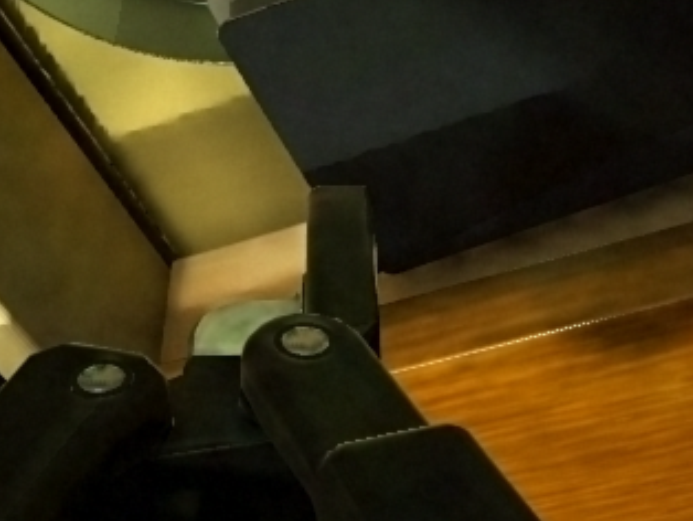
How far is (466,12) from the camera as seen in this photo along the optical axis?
24.8cm

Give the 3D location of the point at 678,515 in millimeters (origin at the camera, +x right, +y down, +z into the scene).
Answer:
(62, 48, 250)

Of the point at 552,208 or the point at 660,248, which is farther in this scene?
the point at 552,208

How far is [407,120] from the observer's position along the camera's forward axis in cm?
27.1

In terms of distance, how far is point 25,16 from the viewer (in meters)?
0.310

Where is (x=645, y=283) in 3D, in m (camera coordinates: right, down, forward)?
(0.047, 0.004, 0.210)

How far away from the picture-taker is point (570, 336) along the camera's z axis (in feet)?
0.694

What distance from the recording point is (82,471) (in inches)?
4.16

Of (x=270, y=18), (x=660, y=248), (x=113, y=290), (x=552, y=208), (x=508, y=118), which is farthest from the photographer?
(x=113, y=290)

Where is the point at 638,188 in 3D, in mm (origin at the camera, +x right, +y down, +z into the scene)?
(66, -16, 301)

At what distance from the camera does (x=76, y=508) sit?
0.105 meters

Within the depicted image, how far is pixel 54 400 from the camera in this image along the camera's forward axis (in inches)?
4.45

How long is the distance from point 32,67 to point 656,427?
0.567 ft

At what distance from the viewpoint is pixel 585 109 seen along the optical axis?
10.88 inches

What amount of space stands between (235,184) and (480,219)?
7.6cm

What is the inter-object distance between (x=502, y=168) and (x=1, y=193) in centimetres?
11.0

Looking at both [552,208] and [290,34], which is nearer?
[290,34]

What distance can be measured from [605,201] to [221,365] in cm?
19.0

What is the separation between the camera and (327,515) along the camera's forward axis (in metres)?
0.103

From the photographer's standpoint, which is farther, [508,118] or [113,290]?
[113,290]

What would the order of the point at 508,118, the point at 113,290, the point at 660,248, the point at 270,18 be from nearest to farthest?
the point at 660,248 < the point at 270,18 < the point at 508,118 < the point at 113,290

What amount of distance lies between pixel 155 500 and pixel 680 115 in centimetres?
19.8

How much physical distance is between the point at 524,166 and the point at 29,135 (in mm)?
115
